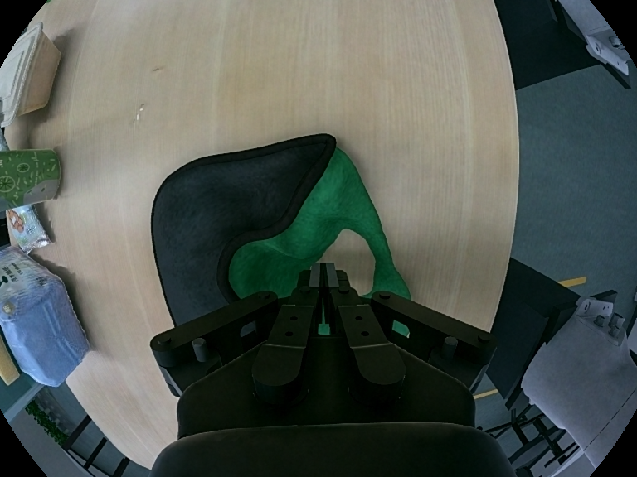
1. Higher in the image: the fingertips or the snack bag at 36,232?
The snack bag at 36,232.
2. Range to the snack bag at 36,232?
16.0 centimeters.
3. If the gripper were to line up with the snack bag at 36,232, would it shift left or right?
Left.
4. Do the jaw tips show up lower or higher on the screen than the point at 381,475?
Higher.
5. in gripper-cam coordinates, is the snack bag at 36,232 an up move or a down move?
Up.
